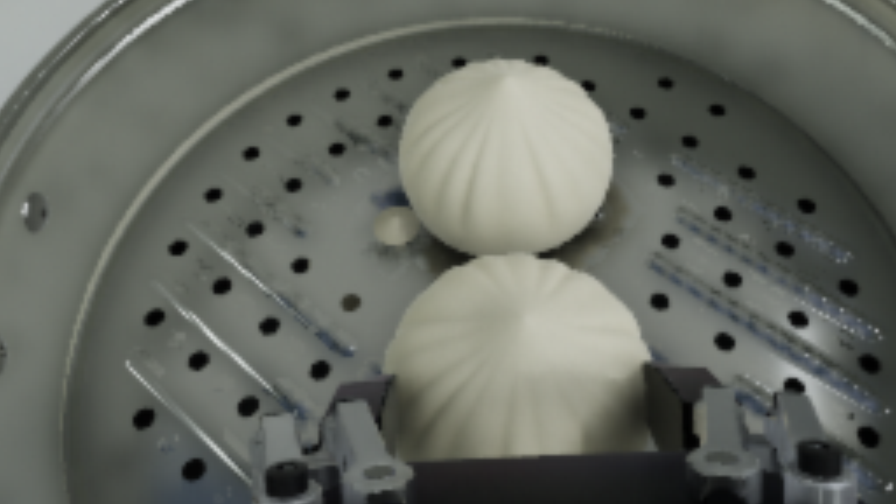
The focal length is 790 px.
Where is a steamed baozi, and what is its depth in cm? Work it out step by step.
Position in the image: (505, 183)
Endpoints: (399, 157), (611, 157)
Apparent span = 611 - 399 = 212 px
True span ~ 7.3 cm
Distance from the camera = focal length * true span / apparent span = 790 * 7.3 / 212 = 27.2 cm
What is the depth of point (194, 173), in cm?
30.4
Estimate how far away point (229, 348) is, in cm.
25.7
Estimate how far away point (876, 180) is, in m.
0.287
